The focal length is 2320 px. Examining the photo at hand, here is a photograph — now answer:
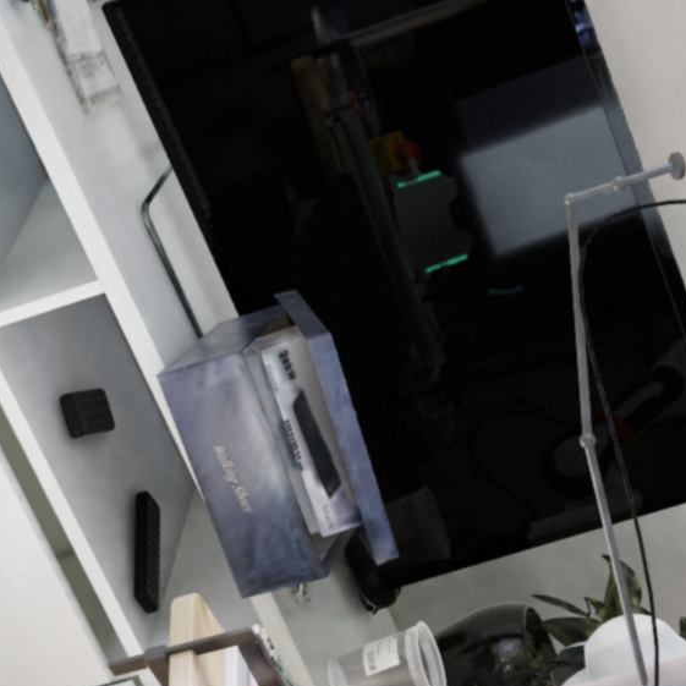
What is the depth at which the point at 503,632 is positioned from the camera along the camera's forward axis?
3342mm

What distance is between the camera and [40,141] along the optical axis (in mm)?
2770

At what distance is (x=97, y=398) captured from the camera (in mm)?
3159

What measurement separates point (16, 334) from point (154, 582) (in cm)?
40.7

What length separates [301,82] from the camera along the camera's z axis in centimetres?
298.7

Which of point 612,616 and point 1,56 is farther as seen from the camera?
point 612,616

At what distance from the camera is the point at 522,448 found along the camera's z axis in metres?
3.213

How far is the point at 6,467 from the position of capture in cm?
295.5

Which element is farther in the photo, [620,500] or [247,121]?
[620,500]

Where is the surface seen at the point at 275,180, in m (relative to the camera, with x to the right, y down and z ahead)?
(-0.089, -0.214, 3.051)

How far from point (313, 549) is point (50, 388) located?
44.3 cm

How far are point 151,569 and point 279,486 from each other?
1.226 feet

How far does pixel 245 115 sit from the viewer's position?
3.012m

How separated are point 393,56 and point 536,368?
1.597 feet

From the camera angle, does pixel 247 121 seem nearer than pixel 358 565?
Yes

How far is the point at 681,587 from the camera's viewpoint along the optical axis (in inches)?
141.92

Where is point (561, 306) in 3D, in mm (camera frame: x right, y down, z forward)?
(294, -49, 3111)
